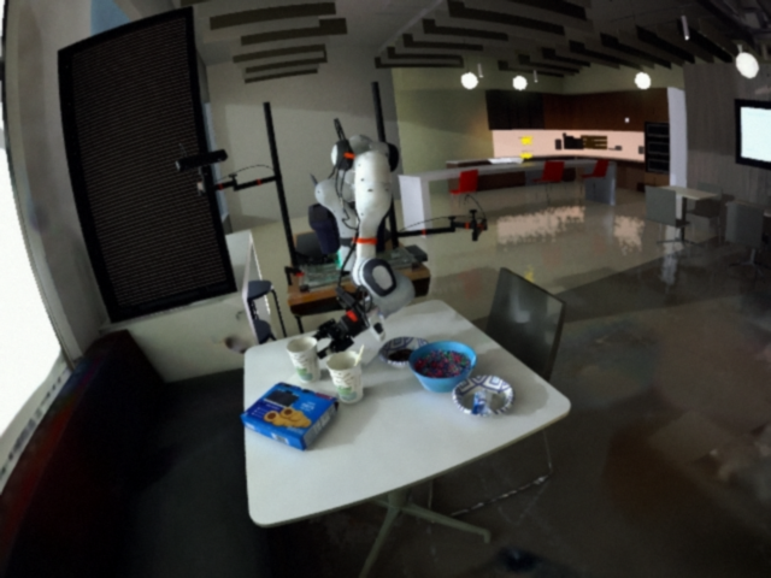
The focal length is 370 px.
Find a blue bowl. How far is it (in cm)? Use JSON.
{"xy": [447, 383], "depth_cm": 86.7}
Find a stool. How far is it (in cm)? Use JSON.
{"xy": [260, 288], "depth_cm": 266.1}
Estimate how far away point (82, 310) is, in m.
1.229
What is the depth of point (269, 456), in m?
0.752
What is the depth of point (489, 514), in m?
1.243
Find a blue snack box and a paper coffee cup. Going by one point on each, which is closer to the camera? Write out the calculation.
Blue snack box: at (281, 408), depth ≈ 85.2 cm
Paper coffee cup: at (309, 360), depth ≈ 97.4 cm
Comparison: 85.2 < 97.4
Answer: blue snack box
